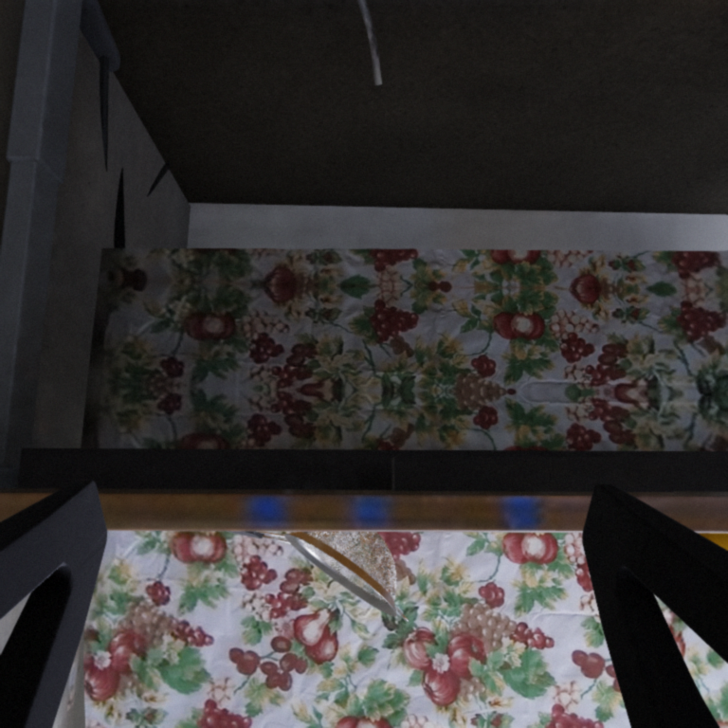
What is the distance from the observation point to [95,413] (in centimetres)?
120.3

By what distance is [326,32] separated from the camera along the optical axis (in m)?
1.191

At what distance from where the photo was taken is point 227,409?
3.924 ft

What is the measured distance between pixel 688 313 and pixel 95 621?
1256 mm

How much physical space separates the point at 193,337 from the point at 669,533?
3.923ft

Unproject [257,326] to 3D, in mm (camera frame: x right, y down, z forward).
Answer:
(-208, -73, 1226)

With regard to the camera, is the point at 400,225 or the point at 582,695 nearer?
the point at 582,695

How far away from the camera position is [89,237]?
1.202 metres

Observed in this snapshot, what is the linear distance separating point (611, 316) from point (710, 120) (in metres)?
0.623

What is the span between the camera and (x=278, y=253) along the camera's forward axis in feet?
4.117

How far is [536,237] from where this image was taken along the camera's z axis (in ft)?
6.364

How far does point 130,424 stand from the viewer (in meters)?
1.194

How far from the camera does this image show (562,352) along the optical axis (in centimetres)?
121.7

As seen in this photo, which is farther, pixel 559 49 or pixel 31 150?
pixel 559 49

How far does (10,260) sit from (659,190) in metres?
1.681

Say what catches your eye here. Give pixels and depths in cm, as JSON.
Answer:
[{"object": "silver sieve", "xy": [341, 579], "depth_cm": 72.0}]

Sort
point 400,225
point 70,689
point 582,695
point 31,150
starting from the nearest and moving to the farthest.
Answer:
point 31,150, point 582,695, point 70,689, point 400,225

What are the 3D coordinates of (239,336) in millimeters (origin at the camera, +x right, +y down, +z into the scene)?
(-242, -52, 1222)
